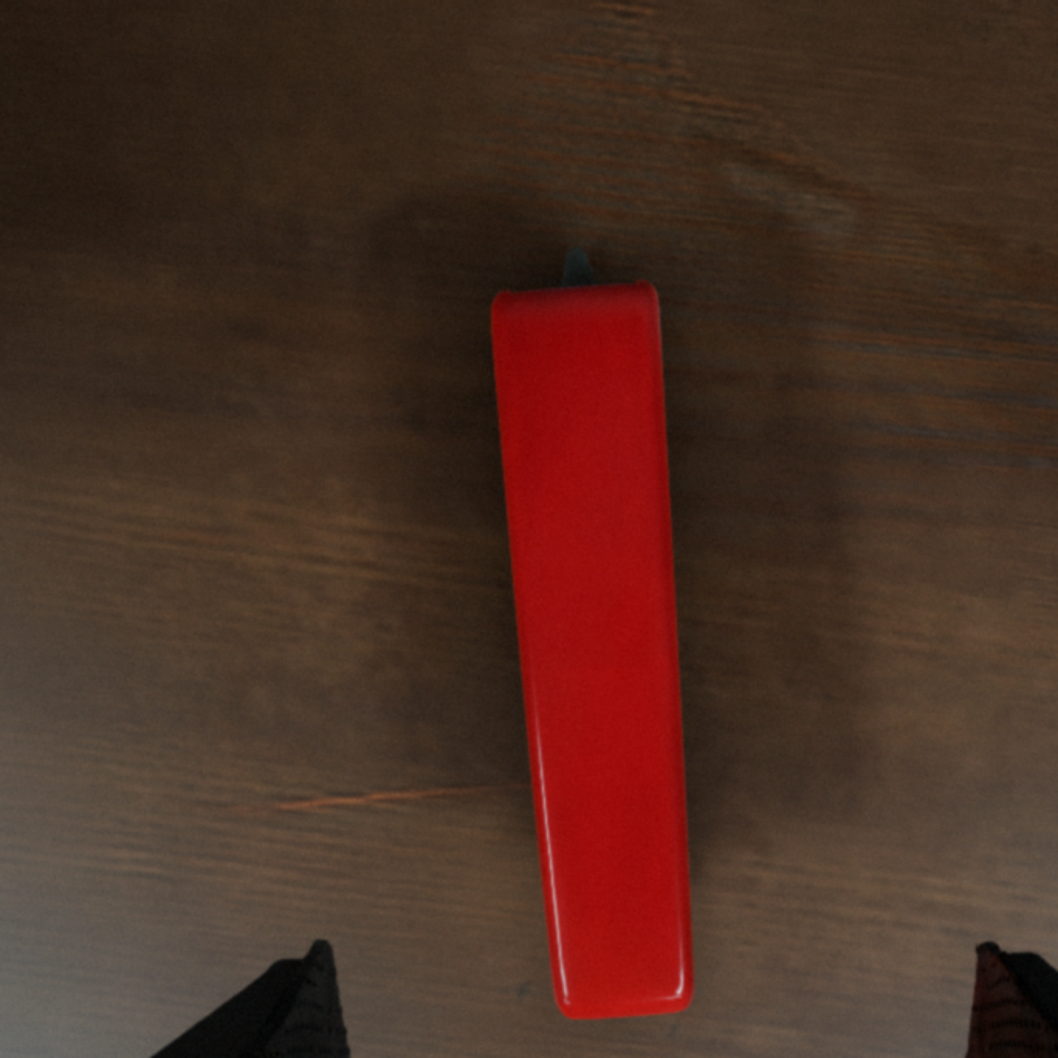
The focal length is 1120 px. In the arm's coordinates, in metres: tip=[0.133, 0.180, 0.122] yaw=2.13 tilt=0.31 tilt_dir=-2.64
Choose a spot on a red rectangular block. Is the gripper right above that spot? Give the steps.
Red rectangular block: pixel (566, 587)
Spot straight below the gripper: (648, 813)
Error right in the image ≈ -0.011 m
Error up in the image ≈ 0.030 m
Image right, in the arm's axes = (cos(yaw), sin(yaw)) = (cos(2.13), sin(2.13)) = (-0.531, 0.848)
Image up, in the arm's axes = (-sin(yaw), cos(yaw)) = (-0.848, -0.531)
Move = error right × image right + error up × image up = -0.011 × (-0.531, 0.848) + 0.030 × (-0.848, -0.531) = (-0.020, -0.025) m
Goal = tip + move = (0.133, 0.180) + (-0.020, -0.025) = (0.113, 0.155) m
Length of the move = √((-0.020)² + (-0.025)²) = 0.032 m
Lined up (within 0.02 m)? 0.032 ≥ 0.02, so no
